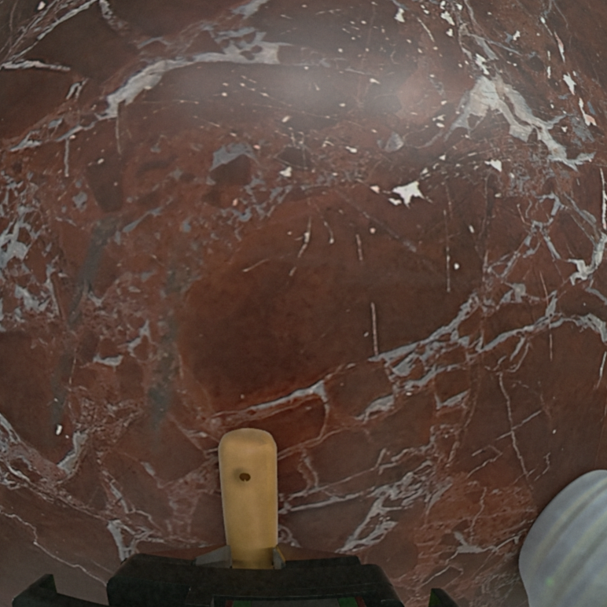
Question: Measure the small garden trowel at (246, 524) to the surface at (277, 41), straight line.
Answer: About 8.2 in.

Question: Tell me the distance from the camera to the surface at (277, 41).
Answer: About 5.6 in.

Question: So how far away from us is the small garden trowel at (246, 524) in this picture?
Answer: About 4.8 in.

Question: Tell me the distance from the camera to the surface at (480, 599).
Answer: About 6.4 in.

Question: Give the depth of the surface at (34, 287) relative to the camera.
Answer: About 5.5 in.

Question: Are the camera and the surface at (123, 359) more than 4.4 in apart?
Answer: Yes.

